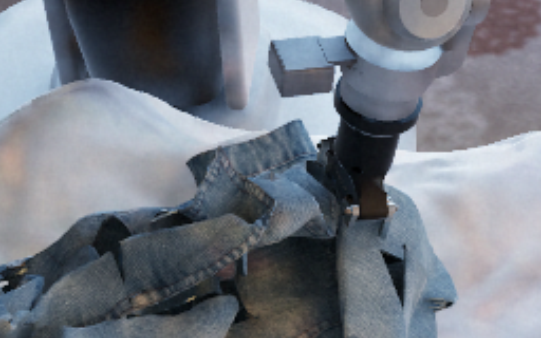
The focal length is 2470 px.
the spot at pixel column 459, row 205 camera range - 2.2 m
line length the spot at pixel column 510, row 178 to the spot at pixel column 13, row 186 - 0.4 m
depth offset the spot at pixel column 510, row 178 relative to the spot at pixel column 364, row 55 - 0.3 m
